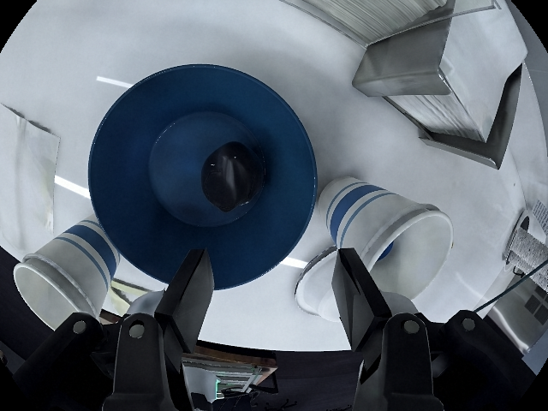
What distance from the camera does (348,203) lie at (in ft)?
0.555

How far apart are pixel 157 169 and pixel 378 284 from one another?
23.0 cm

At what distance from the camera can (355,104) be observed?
195 mm

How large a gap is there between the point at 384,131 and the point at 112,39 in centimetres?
30.8

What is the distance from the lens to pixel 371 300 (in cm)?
5.4

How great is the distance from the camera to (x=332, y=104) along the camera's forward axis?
19.2cm

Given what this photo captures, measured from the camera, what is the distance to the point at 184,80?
119 millimetres

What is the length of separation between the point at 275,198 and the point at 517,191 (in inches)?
28.01

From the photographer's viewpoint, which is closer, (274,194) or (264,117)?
(264,117)

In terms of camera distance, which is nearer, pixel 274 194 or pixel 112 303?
pixel 274 194

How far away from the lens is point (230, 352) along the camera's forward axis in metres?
0.594

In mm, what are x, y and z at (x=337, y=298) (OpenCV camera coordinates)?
(25, 37, 78)

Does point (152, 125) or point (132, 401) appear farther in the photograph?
point (152, 125)

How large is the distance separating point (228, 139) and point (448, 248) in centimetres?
21.0

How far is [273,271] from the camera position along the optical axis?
0.262m

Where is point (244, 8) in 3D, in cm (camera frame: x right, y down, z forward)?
(-2.7, -18.3, 14.0)

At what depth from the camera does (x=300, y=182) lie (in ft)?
0.536

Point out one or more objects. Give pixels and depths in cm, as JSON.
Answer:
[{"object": "paper cup", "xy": [60, 302], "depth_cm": 12.2}, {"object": "metal napkin holder", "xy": [413, 62], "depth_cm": 10.4}]
